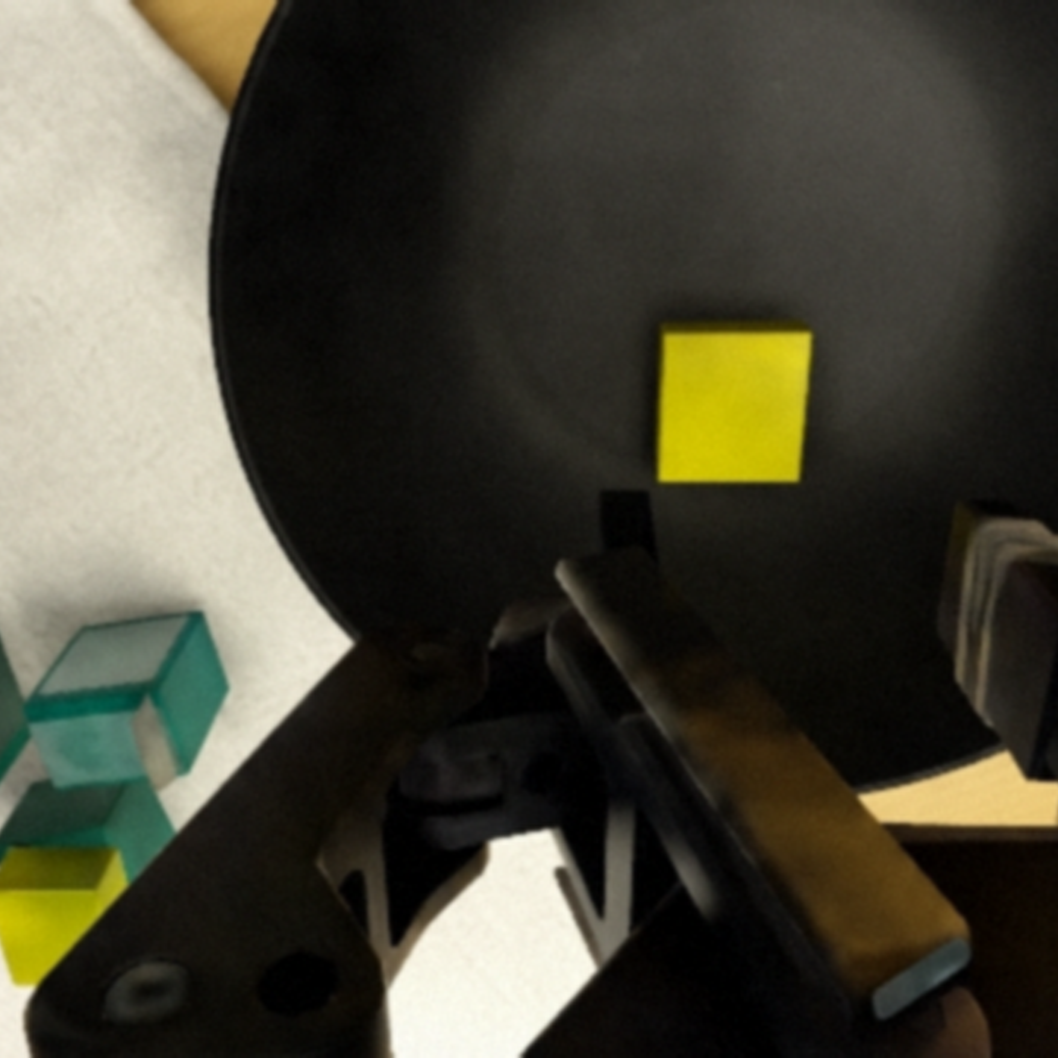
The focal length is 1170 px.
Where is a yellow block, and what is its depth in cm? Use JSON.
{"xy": [762, 389], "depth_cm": 23.3}
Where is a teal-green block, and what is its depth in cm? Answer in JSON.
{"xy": [119, 727], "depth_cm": 24.8}
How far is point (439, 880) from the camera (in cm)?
12.2
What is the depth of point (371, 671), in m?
0.116
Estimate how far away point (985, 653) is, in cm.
14.9
